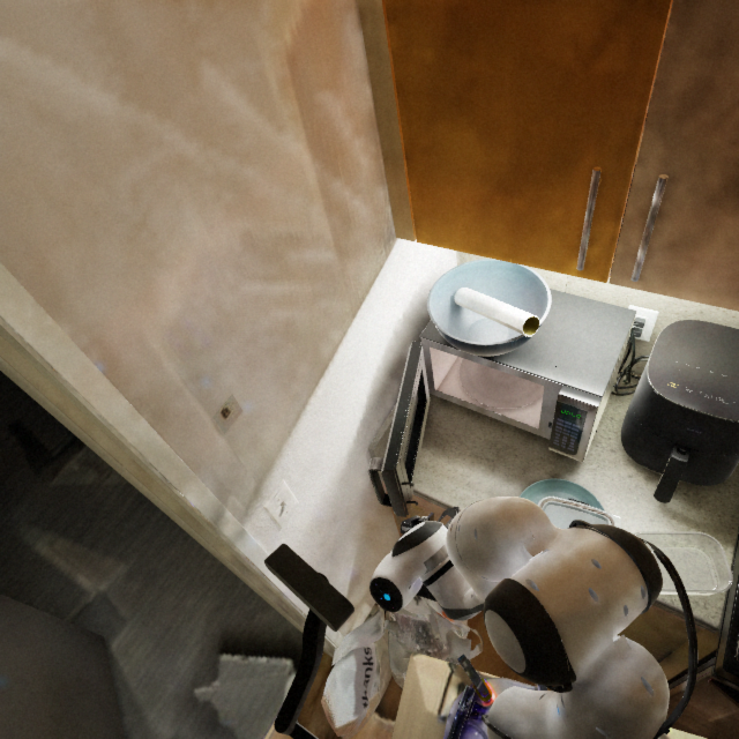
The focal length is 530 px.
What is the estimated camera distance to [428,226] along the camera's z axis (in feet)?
3.691

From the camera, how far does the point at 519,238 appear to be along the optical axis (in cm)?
102.8

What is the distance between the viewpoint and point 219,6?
0.635 m

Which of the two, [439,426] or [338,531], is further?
[439,426]

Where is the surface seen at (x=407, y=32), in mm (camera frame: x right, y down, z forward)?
(60, -535, 840)

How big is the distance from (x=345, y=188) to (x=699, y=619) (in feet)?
3.828

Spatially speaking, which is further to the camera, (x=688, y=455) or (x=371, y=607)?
(x=371, y=607)

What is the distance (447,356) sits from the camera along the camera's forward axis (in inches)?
61.76

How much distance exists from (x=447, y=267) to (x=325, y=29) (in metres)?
0.812

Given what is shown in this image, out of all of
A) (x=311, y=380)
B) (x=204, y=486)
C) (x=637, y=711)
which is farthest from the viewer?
(x=311, y=380)

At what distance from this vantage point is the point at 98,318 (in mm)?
626

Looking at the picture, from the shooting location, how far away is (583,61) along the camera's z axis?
744 millimetres

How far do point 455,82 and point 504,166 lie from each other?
0.162m

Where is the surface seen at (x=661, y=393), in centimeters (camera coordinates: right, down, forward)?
(64.3, 5.2, 116.6)

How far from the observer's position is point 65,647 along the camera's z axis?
1905mm

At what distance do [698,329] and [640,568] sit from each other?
0.866 meters

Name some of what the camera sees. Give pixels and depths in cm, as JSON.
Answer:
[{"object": "cardboard tube", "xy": [469, 299], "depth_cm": 133.0}, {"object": "teal disc", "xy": [574, 490], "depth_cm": 135.2}, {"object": "microwave", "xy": [566, 361], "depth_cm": 127.8}, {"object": "black air fryer", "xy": [689, 397], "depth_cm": 114.6}, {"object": "white bag", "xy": [368, 664], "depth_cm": 170.4}]

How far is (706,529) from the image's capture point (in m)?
1.253
